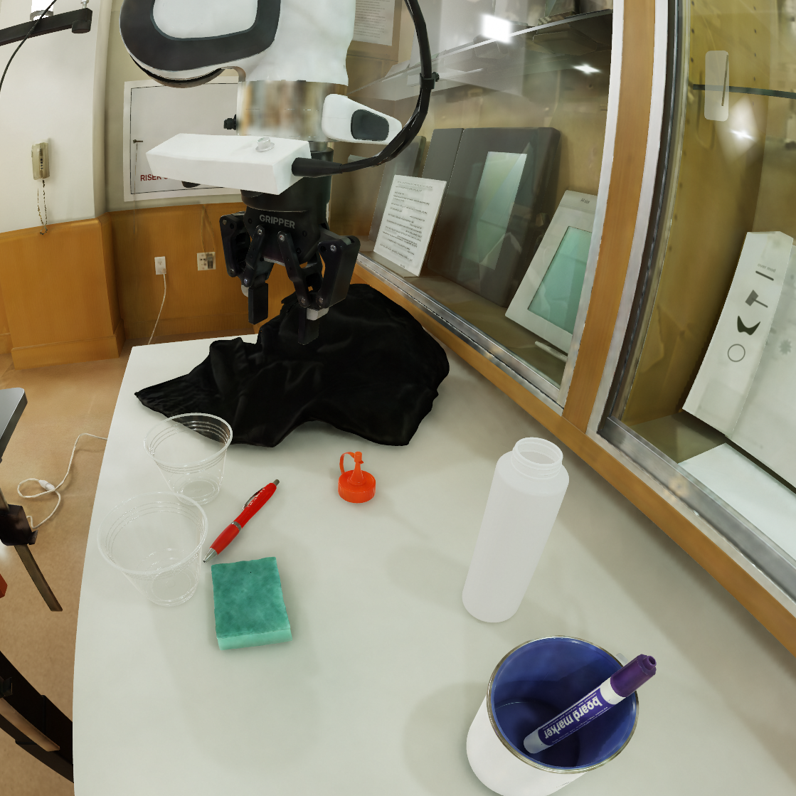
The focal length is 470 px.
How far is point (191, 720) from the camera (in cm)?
25.4
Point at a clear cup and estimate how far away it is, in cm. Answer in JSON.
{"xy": [141, 531], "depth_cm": 36.7}
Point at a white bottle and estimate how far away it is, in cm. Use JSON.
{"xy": [536, 486], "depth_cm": 29.2}
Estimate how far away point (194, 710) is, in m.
0.263
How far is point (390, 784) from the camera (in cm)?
22.7
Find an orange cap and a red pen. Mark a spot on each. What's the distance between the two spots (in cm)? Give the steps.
Orange cap: at (361, 486), depth ≈ 49.5 cm
Red pen: at (224, 536), depth ≈ 41.4 cm
Offset in the image plane ≈ 13.4 cm
Depth offset = 49.5 - 41.4 = 8.1 cm
Total distance = sqrt(offset in the image plane^2 + depth offset^2) = sqrt(13.4^2 + 8.1^2) = 15.7 cm
